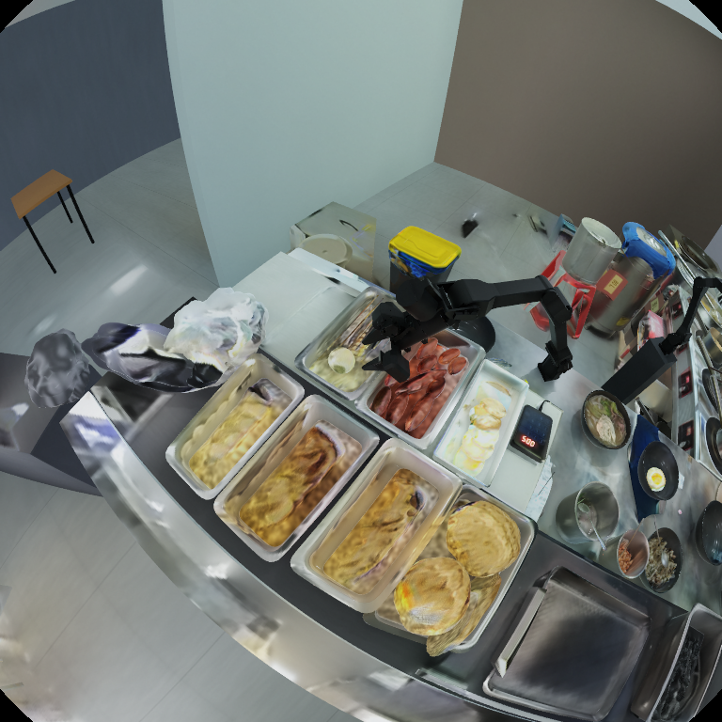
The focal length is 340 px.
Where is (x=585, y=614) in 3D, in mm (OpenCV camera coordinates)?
(504, 569, 481)

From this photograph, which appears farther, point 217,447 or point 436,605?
point 217,447

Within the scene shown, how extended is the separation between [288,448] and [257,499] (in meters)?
0.134

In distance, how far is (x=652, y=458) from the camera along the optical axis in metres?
0.775

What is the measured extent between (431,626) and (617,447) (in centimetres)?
73.5

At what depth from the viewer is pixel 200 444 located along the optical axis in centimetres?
67.6

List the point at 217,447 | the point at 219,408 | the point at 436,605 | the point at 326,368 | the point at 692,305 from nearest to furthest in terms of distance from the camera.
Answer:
the point at 436,605 < the point at 217,447 < the point at 219,408 < the point at 326,368 < the point at 692,305

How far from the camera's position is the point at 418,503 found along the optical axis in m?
0.612

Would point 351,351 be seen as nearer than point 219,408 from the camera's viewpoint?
No

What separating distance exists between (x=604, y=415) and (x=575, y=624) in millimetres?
598

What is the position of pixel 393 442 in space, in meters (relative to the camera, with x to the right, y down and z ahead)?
(0.064, 0.160, 0.648)

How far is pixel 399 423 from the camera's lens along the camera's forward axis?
715mm

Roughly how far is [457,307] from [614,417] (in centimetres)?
68.3

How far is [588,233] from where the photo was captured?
157.5 cm

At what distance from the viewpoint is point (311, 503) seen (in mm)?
608

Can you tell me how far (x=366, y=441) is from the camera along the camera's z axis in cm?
67.4

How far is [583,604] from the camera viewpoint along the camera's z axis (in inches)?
19.51
